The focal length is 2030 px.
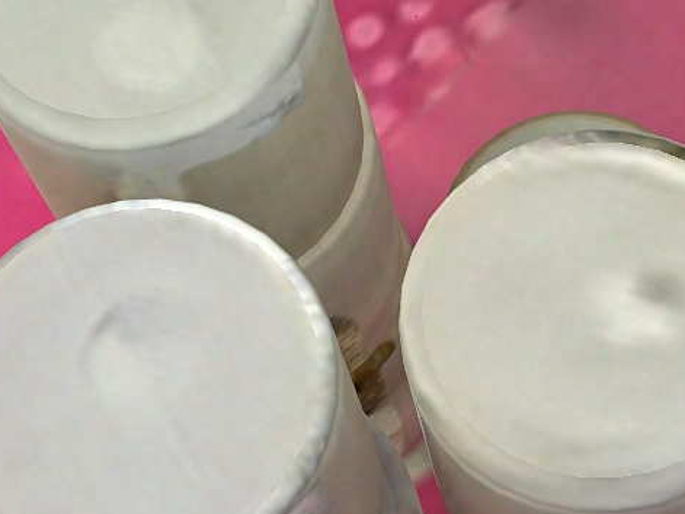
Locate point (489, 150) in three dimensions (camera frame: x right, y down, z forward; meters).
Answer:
(0.068, -0.049, 0.931)

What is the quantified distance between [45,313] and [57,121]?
67mm

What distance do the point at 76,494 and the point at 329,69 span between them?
0.182 meters

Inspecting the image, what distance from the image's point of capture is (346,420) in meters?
0.637

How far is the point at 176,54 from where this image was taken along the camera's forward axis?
0.666 meters

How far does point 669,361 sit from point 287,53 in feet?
0.539

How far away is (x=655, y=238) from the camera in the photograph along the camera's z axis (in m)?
0.619

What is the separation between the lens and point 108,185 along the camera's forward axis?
68.9cm

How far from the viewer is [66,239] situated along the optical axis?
645 mm

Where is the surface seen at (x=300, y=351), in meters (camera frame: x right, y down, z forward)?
(-0.013, 0.029, 0.619)

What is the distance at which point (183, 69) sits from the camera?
0.663 m

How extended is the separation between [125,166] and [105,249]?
0.138ft

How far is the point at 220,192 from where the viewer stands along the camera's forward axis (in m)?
0.701

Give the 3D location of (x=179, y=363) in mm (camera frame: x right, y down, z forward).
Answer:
(-49, 32, 623)

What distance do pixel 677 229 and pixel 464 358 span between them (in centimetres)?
7.7

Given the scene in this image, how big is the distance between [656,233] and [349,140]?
0.172 meters

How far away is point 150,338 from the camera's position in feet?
2.059

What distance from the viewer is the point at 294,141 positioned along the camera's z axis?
70.5cm
